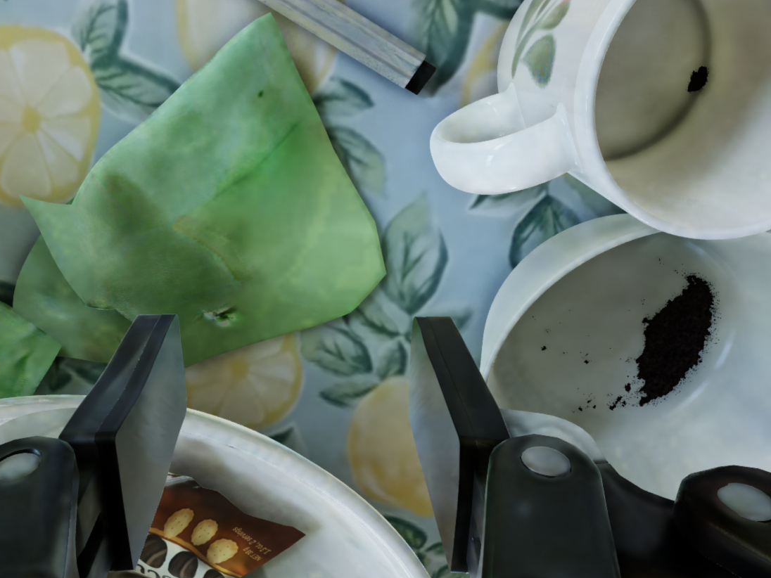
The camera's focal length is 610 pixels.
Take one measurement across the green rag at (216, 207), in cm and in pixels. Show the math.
Physical span ≈ 16.6 cm
Opposite edges: (12, 309), (334, 150)
Span in the image = √((334 - 12)² + (309 - 150)²) = 359 px
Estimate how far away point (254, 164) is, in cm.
25.0
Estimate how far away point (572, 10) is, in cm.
18.1
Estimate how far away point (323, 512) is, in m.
0.305
